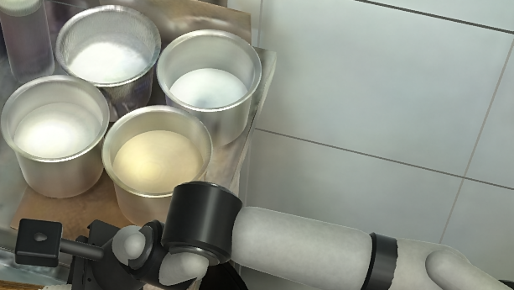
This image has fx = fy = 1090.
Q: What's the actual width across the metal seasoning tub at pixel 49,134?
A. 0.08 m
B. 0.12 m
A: B. 0.12 m
